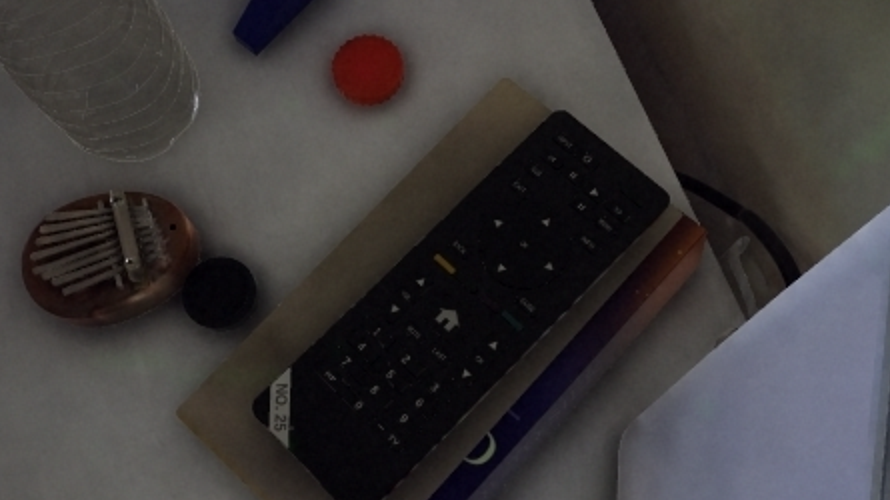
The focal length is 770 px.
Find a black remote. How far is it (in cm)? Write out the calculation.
Location: (385, 359)
Opposite edges: (303, 465), (616, 152)
Apparent span = sqrt((616 - 303)^2 + (465 - 152)^2) = 443 px
Physical span ≈ 15.8 cm
Depth = focal length * physical span / apparent span = 770 * 15.8 / 443 = 27.5 cm
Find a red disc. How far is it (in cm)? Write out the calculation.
Location: (367, 75)
Opposite edges: (332, 70), (404, 70)
Apparent span = 404 - 332 = 72 px
Physical span ≈ 3.2 cm
Depth = focal length * physical span / apparent span = 770 * 3.2 / 72 = 34.2 cm
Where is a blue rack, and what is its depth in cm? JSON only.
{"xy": [263, 17], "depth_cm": 34.6}
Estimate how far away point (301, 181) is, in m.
0.340
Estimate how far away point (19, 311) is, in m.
0.331
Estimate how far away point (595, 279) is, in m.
0.269
